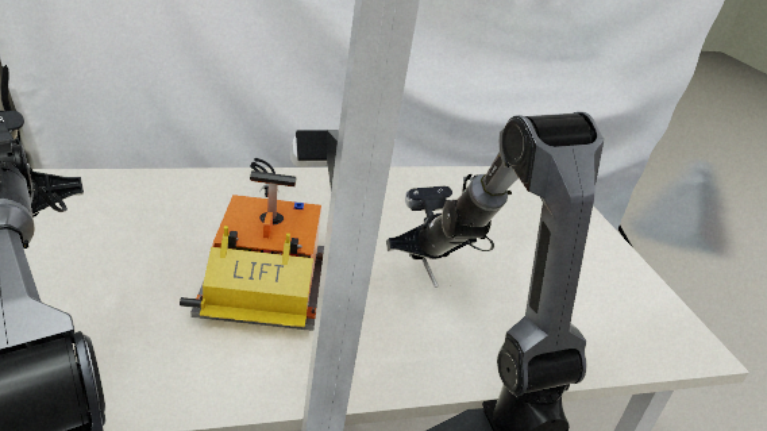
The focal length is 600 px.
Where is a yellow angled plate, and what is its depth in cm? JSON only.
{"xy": [262, 287], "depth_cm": 94.5}
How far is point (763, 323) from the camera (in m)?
2.31
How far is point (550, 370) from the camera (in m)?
0.73
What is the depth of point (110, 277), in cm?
103.3
